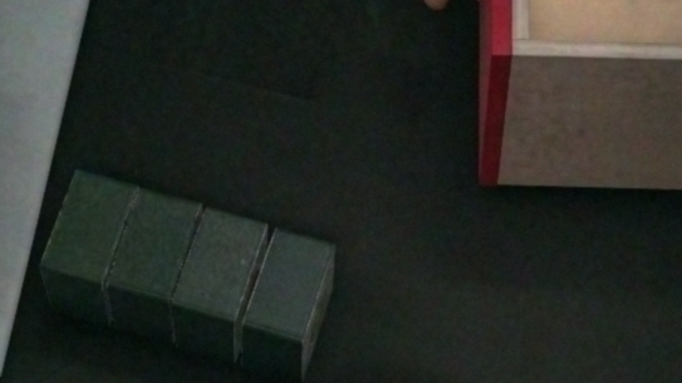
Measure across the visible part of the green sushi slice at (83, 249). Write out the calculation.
Actual span ≈ 4.9 cm
Edges: (71, 314), (99, 174)
Apparent span = √((99 - 71)² + (314 - 174)²) = 143 px
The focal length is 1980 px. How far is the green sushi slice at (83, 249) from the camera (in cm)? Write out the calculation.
Distance = focal length · actual span / apparent span = 1980 · 4.9 / 143 = 67.8 cm
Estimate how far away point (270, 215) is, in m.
0.68
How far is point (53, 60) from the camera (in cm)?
69.4
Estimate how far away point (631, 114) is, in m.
0.64
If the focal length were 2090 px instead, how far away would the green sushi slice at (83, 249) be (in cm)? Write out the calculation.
Distance = focal length · actual span / apparent span = 2090 · 4.9 / 143 = 71.6 cm
